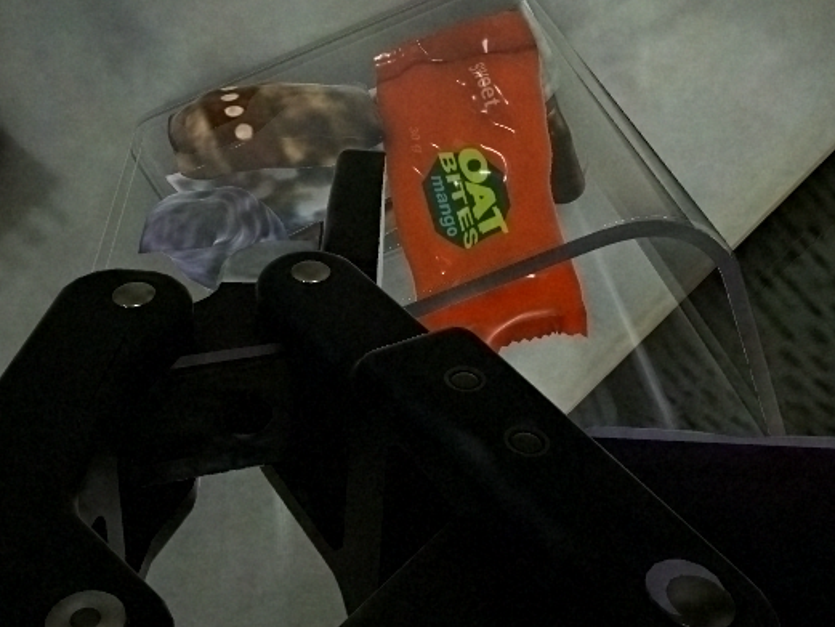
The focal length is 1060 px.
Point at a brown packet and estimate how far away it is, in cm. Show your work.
Location: (218, 111)
Edge pixels: (182, 125), (257, 87)
Span in pixels = sqrt((257 - 182)^2 + (125 - 87)^2) = 84 px
Real span ≈ 2.6 cm
Depth = focal length * real span / span in pixels = 1060 * 2.6 / 84 = 32.8 cm
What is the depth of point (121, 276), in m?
0.114
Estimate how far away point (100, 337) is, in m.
0.104
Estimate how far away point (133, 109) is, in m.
0.345
